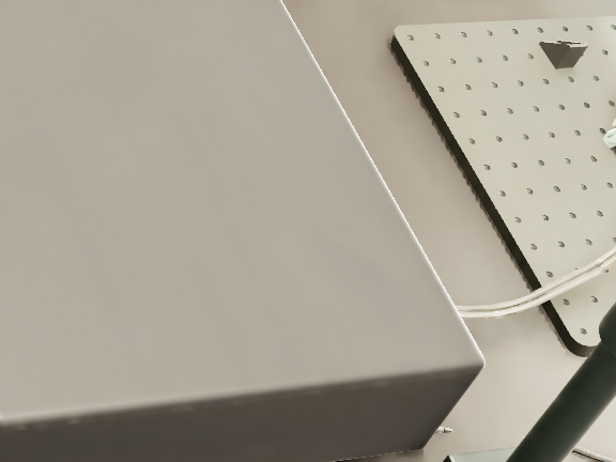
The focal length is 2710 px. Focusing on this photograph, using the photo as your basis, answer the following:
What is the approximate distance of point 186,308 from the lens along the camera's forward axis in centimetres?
159.3

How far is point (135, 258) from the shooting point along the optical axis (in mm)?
1602

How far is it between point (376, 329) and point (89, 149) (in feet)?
0.678

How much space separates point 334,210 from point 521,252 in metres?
0.227

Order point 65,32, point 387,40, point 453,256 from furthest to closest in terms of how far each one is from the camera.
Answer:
point 387,40 → point 453,256 → point 65,32

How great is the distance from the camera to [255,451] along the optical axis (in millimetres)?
1631

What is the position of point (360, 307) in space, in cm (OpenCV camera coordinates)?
(3.2, 4.7, 165.7)

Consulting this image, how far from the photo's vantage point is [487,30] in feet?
6.701

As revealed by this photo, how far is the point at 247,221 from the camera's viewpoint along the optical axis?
166.5cm

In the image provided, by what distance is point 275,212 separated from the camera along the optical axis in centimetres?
168.2

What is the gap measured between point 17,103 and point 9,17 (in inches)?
2.94

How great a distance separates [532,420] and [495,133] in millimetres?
258

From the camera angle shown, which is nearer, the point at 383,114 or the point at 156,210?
the point at 156,210

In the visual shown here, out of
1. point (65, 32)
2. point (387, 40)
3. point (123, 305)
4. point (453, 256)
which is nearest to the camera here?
point (123, 305)

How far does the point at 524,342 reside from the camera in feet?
6.056

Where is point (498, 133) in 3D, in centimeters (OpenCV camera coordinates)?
(13.8, -7.1, 196.6)

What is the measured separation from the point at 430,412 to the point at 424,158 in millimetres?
290

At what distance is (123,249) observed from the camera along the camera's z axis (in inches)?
63.11

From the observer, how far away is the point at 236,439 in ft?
5.275

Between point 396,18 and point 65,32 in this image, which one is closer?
point 65,32

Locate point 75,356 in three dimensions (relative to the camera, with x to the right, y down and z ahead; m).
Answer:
(-0.131, 0.071, 1.530)

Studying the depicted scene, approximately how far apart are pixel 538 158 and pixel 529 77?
0.087m

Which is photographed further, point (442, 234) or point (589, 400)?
point (442, 234)
